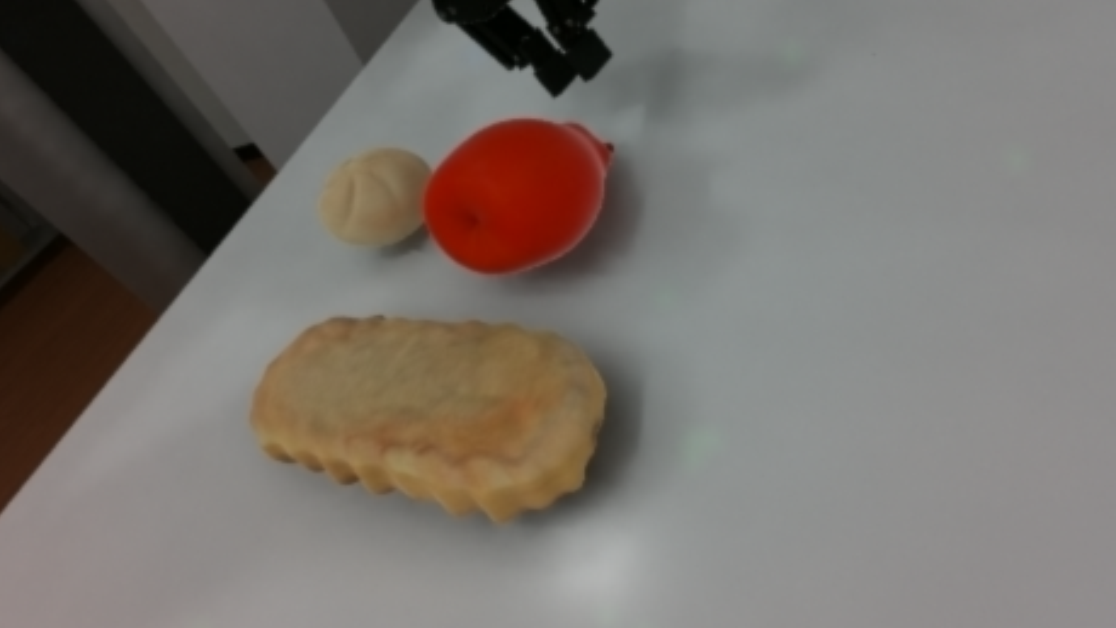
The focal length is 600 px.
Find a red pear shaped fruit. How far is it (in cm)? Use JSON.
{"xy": [522, 187], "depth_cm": 22.5}
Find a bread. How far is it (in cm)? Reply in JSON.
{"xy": [338, 401], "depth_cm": 21.6}
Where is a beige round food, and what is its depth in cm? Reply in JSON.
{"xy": [348, 212], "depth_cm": 30.6}
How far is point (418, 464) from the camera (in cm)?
18.2
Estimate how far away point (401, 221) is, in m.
0.313
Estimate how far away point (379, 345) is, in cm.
22.8
